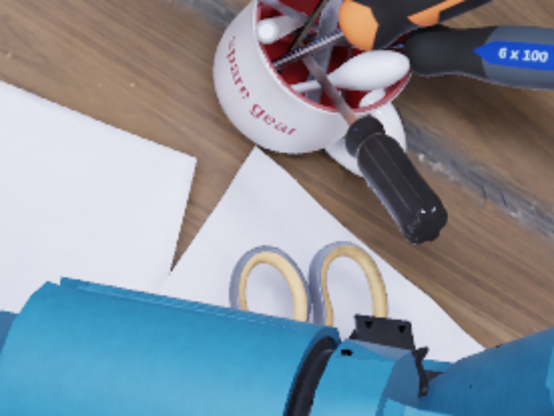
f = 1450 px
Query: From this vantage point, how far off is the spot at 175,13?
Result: Around 33.6 inches
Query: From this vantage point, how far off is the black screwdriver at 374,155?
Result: Around 27.8 inches
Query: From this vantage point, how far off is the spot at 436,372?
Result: Around 22.0 inches
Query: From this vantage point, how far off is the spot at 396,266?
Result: Around 33.9 inches
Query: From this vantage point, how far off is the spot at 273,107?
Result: Around 31.1 inches
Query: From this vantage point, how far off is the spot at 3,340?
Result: Around 18.3 inches
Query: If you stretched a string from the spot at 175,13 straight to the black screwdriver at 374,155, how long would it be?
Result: Around 7.9 inches
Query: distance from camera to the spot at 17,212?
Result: Around 31.0 inches
